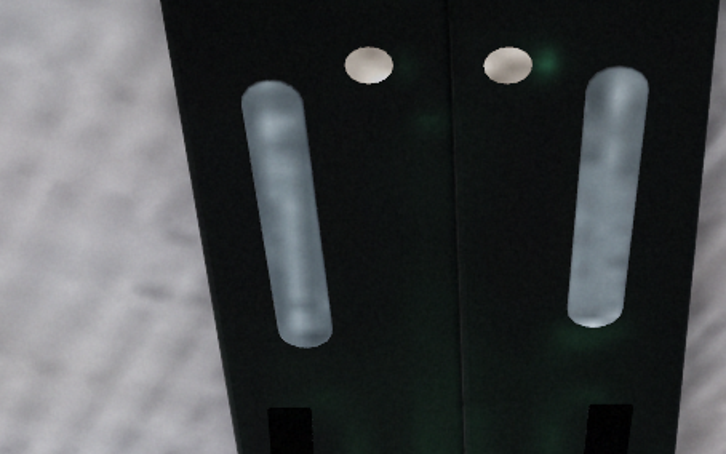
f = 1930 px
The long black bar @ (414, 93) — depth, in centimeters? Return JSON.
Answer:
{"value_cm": 22.0}
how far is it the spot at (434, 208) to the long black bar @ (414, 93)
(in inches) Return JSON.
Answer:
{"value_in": 0.7}
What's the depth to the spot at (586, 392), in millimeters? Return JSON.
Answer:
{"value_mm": 258}
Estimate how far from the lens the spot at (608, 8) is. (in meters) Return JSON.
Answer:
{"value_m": 0.211}
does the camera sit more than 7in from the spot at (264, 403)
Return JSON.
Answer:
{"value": true}
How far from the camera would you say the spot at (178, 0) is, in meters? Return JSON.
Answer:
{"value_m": 0.211}
